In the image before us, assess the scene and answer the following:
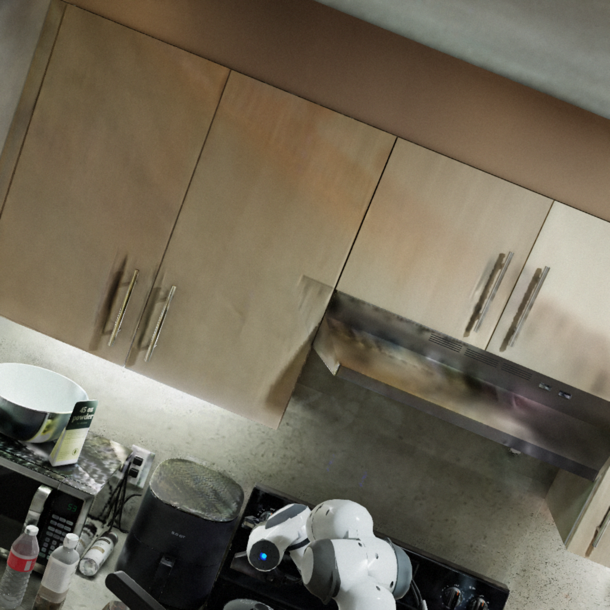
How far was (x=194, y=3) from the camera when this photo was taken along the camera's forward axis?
1978 mm

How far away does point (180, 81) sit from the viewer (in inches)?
78.87

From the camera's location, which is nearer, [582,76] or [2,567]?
[582,76]

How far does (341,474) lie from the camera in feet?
8.112

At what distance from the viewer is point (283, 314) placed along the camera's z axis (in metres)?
2.087

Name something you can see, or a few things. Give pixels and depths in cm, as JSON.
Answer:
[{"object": "black air fryer", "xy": [168, 531], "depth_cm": 223.8}, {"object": "cabinet door", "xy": [259, 284], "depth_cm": 207.8}, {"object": "clear water bottle", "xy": [25, 556], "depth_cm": 201.9}, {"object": "white cylindrical container", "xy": [102, 550], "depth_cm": 234.3}]

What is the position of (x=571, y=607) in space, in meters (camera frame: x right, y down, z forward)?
(0.763, 0.865, 2.485)

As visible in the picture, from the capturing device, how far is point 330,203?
6.641 feet

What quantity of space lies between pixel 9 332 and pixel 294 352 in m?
0.905

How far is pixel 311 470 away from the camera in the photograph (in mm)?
2479

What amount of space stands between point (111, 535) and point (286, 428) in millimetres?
572

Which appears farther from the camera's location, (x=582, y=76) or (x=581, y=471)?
(x=581, y=471)

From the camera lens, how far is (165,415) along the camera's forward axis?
97.96 inches

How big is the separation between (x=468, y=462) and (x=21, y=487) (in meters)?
1.191

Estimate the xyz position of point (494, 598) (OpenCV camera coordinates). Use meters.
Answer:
(0.518, 0.801, 2.372)

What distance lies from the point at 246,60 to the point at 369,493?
4.071ft

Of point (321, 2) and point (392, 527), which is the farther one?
point (392, 527)

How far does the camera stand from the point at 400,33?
1.915 m
